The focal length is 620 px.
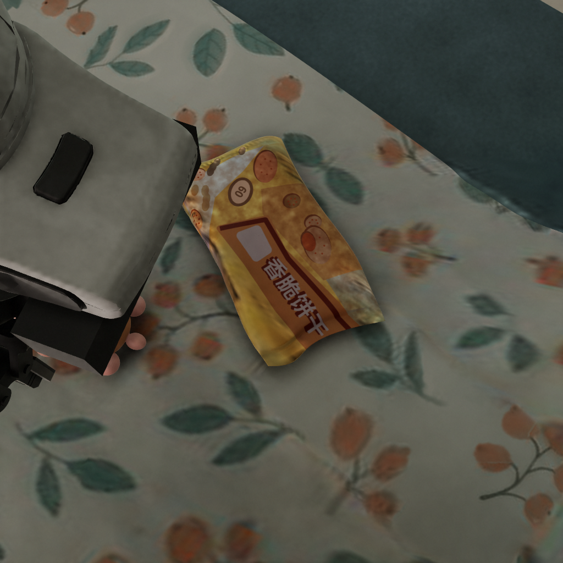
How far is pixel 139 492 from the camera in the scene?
0.384 metres

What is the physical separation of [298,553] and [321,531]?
0.062 feet

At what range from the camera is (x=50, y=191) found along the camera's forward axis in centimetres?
17.4

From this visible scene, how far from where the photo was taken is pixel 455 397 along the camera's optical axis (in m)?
0.412

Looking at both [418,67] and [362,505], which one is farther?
[418,67]

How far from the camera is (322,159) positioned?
18.52 inches

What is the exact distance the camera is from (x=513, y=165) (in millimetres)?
477

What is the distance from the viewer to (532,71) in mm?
509

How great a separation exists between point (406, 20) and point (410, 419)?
13.04 inches

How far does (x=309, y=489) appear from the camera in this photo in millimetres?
388

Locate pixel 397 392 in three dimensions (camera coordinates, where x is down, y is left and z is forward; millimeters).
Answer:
(74, -77, 412)

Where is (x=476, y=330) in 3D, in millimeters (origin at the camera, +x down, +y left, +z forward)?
(34, -135, 429)

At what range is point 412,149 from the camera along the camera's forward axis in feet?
1.562

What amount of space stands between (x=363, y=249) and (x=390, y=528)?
18.6 centimetres

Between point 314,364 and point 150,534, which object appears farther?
point 314,364

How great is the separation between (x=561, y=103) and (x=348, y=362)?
27.9 centimetres

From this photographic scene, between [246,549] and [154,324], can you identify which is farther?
[154,324]
